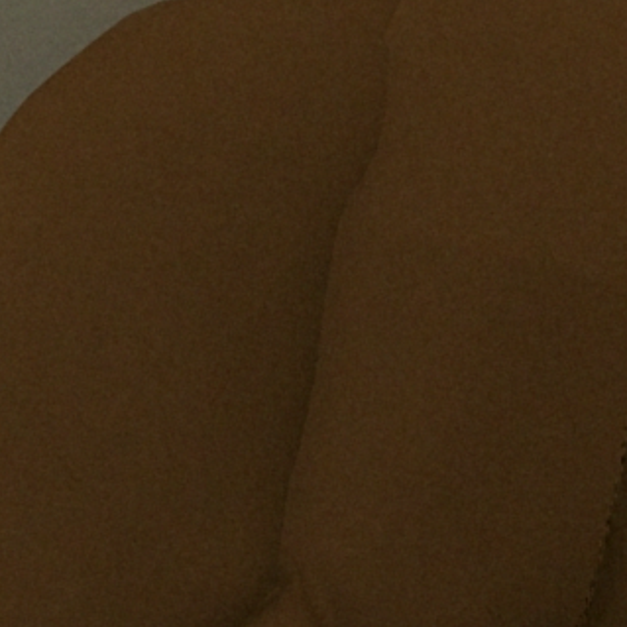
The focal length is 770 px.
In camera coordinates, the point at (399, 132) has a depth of 2.5 inches.
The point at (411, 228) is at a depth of 2.3 inches.
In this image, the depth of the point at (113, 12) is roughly 5.0 inches.
